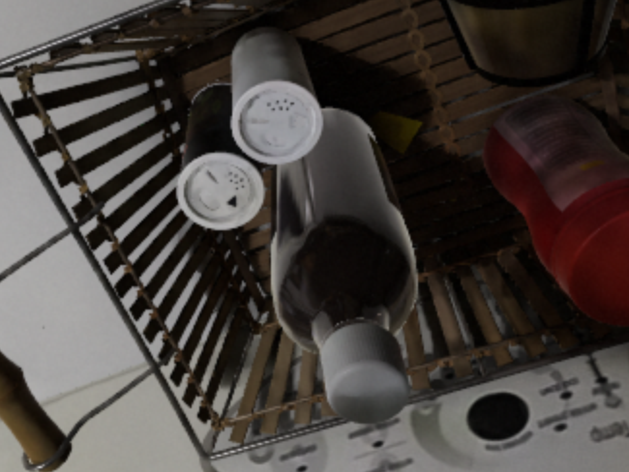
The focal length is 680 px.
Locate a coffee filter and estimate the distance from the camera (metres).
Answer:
(540,14), 0.288 metres

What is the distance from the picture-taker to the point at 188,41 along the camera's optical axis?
0.347m

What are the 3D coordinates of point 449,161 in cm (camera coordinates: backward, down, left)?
(-43.0, -4.9, -8.2)

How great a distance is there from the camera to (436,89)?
0.390 metres

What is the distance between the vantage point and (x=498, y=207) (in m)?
0.437

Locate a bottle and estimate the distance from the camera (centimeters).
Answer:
(329, 269), 27.7 centimeters

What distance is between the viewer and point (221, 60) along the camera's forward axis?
370 millimetres

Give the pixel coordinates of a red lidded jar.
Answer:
(542, 136)

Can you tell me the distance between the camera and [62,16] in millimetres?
358

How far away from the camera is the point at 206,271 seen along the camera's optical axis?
1.342 ft

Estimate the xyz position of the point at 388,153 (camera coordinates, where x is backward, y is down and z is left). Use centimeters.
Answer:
(-41.0, -5.2, -4.3)

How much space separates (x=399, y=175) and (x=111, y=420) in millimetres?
259

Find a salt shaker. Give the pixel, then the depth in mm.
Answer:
(269, 68), 303 mm

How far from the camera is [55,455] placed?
0.333m

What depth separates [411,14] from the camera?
0.365 metres
